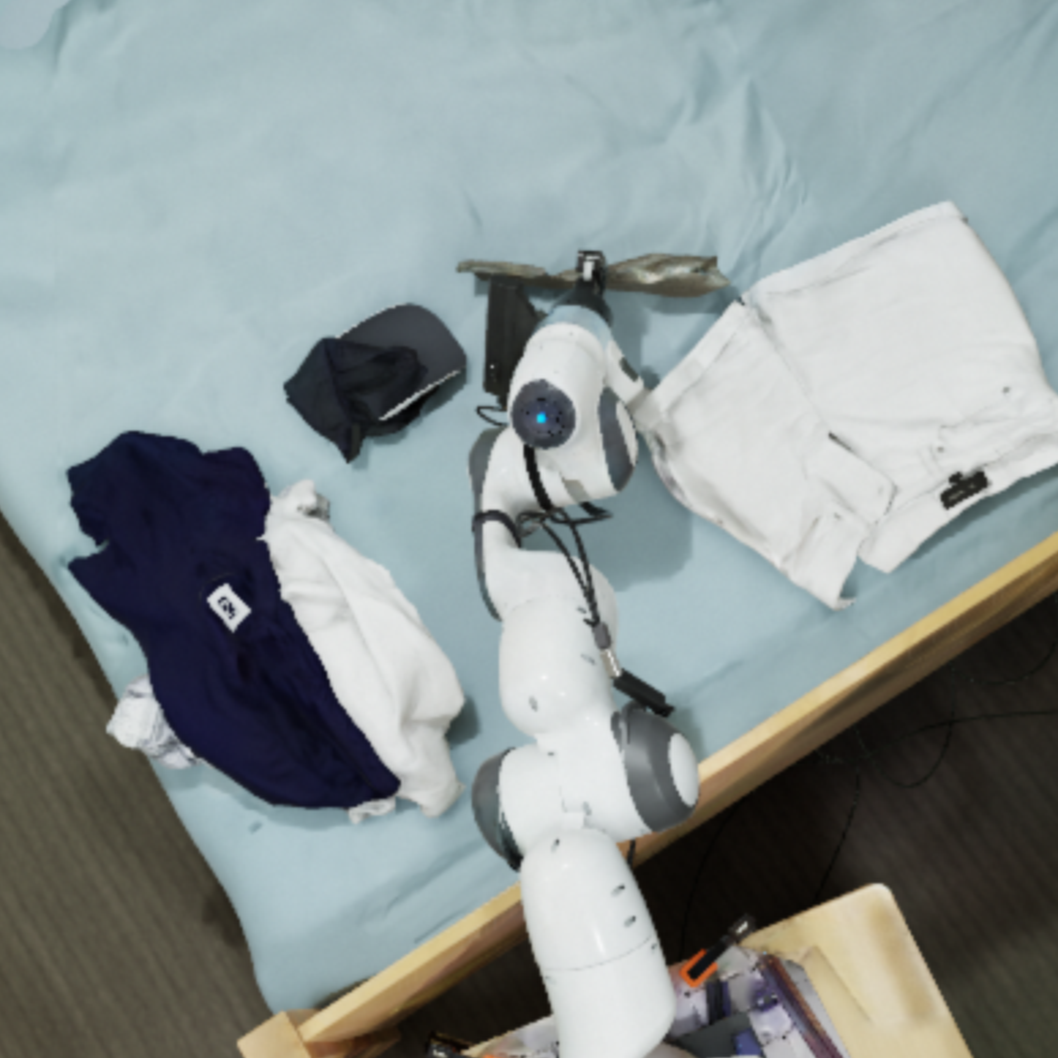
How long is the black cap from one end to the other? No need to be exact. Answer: 0.2 meters
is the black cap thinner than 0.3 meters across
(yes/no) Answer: yes
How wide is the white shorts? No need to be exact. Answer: 0.4 meters
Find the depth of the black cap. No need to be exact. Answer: 2.1 meters
